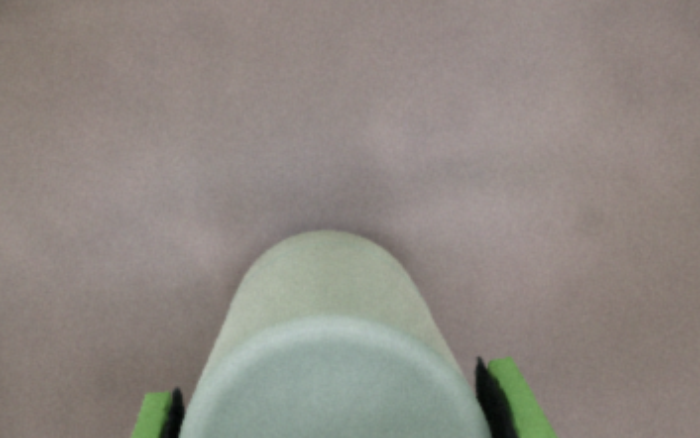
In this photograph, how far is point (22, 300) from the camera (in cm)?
28.0

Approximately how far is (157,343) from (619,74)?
9.60 inches

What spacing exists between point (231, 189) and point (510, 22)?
0.147 meters

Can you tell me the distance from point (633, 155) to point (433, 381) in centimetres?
20.7

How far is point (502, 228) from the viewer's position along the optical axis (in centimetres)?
29.1

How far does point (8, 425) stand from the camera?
28.1 cm

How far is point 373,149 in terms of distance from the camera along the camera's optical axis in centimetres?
28.7

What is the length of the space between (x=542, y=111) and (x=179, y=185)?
0.169 m

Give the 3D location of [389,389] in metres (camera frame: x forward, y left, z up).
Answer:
(0.128, -0.007, -0.035)

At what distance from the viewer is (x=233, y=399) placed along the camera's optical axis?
0.414ft

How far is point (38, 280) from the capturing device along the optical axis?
280 mm

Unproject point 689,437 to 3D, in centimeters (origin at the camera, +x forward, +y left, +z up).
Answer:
(29.8, -15.0, -9.8)

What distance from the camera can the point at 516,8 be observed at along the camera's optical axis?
0.288 metres

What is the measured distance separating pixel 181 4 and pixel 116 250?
0.120m

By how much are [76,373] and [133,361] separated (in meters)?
0.029

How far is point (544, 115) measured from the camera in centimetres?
29.0

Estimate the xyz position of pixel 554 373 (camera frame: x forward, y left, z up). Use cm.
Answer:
(29.4, -9.1, -7.0)

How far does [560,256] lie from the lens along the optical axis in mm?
292
